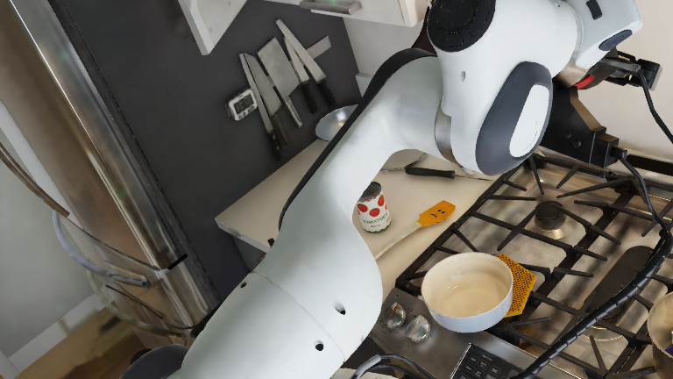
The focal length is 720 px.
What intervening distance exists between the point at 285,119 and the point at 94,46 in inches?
24.44

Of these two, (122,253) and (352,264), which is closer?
(352,264)

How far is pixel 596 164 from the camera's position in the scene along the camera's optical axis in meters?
0.721

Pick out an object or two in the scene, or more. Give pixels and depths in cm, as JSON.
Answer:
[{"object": "round container", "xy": [482, 298], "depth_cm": 144.2}, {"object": "range knob", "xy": [417, 332], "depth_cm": 145.5}, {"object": "kitchen timer", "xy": [244, 100], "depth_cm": 197.5}, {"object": "refrigerator door", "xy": [37, 40], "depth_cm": 161.0}]

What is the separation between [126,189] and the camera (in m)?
1.854

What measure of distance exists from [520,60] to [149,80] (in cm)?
133.2

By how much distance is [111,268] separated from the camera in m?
2.351

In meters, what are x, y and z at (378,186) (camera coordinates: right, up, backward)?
(0.102, 0.007, -1.758)

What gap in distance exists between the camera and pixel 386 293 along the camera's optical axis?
5.283ft

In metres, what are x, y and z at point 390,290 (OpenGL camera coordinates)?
(0.121, -0.227, -1.614)

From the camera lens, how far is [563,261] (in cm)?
151.2

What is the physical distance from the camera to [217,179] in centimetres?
202.2

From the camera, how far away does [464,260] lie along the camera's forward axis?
1475mm

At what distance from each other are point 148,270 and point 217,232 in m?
0.230

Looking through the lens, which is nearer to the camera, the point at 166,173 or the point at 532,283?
the point at 532,283

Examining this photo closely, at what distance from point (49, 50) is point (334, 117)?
2.835 feet

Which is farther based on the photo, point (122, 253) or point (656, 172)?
point (122, 253)

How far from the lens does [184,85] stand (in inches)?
73.69
